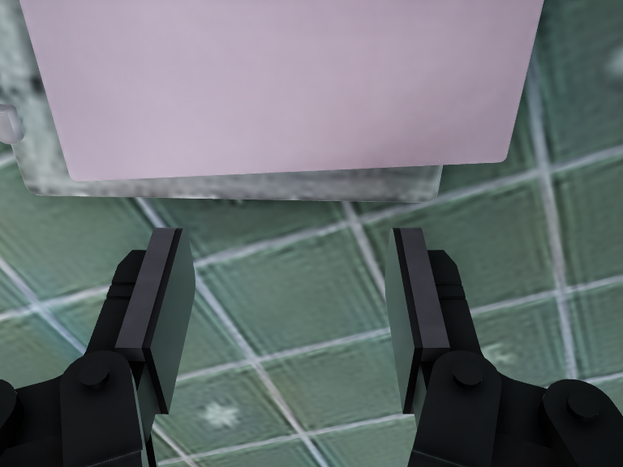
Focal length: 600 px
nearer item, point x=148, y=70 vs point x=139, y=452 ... point x=139, y=452
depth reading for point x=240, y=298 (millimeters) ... 180
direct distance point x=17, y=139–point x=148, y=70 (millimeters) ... 39
